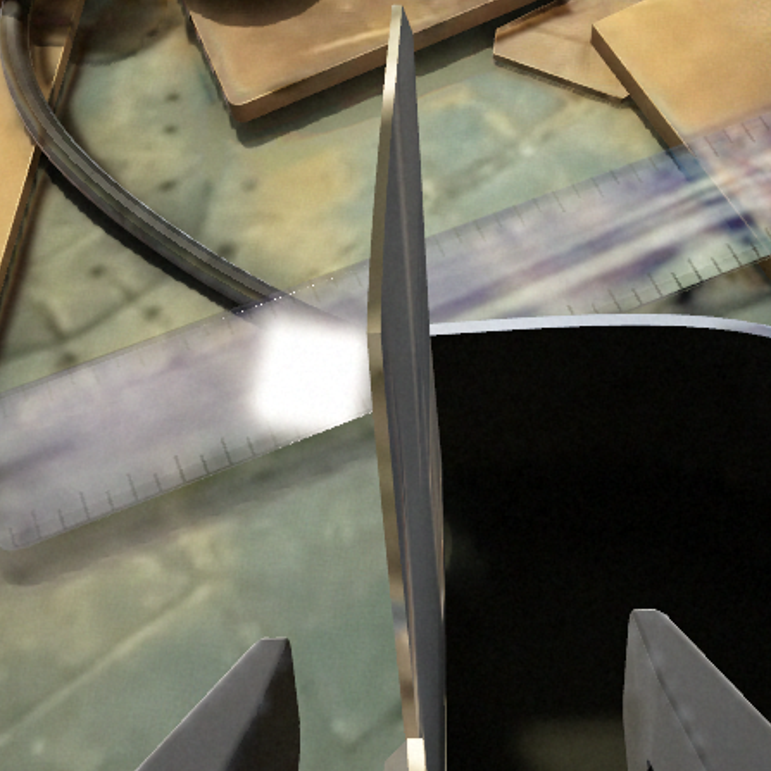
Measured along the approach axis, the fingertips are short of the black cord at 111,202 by 0.169 meters.
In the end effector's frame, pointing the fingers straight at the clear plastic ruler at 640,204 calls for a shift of 0.041 meters right and 0.014 meters down.
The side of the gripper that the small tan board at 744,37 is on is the right.
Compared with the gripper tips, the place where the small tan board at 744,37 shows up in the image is higher.
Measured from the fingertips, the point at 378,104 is 0.206 meters away.
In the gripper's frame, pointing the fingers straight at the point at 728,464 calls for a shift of 0.050 meters right and 0.038 meters down.
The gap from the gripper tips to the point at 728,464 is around 0.112 meters.
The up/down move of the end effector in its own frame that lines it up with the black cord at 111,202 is 0.015 meters down.
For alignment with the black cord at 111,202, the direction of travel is left.
